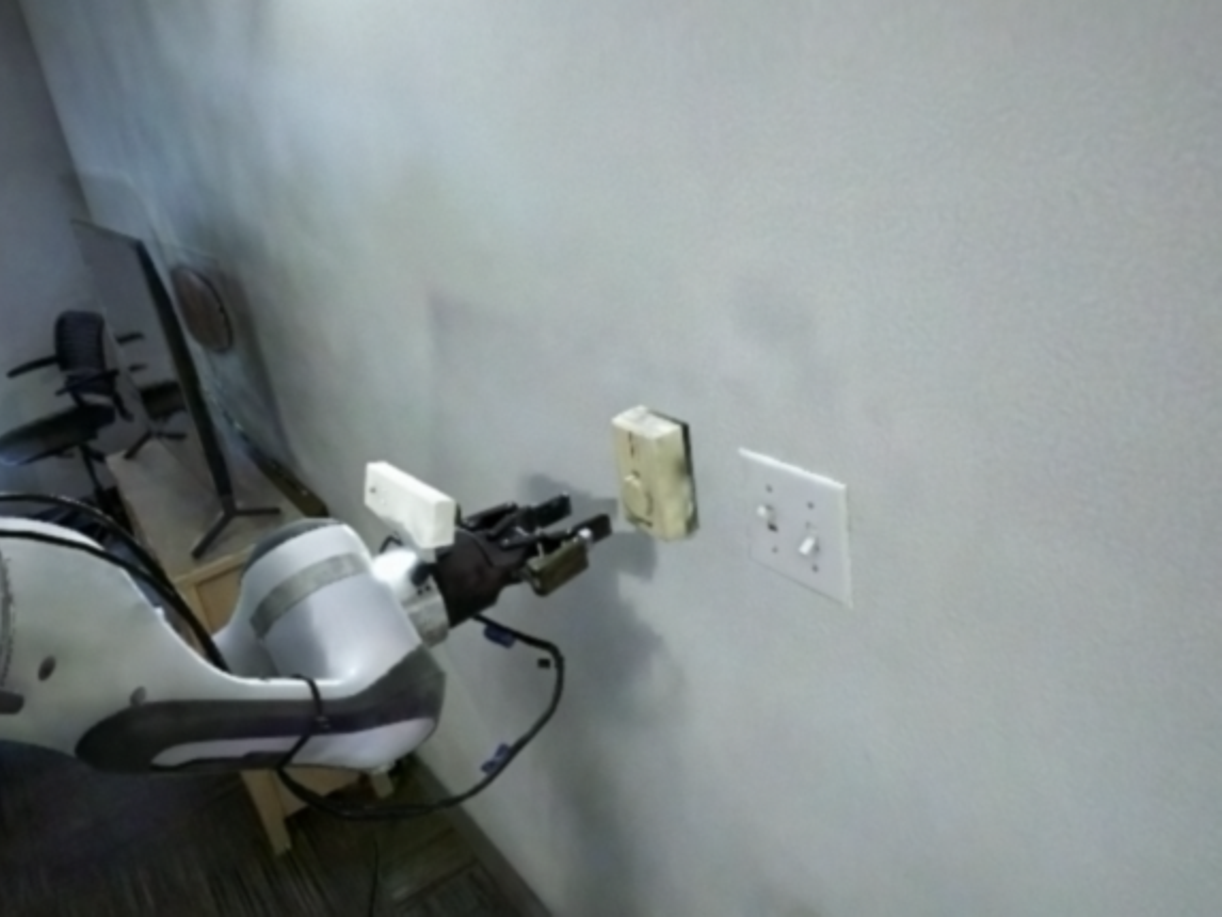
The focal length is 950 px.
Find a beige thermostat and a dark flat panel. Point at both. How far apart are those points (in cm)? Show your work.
Beige thermostat: at (640, 429), depth ≈ 88.4 cm
Dark flat panel: at (150, 361), depth ≈ 219.5 cm
Difference in the image plane ≈ 100.4 cm
Depth difference = 219.5 − 88.4 = 131.1 cm
Distance = √(difference in the image plane² + depth difference²) = √(100.4² + 131.1²) = 165.1 cm
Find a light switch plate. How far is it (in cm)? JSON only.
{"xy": [760, 483], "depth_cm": 81.3}
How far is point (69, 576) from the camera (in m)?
0.480
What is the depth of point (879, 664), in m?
0.770
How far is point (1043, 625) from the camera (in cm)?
62.3
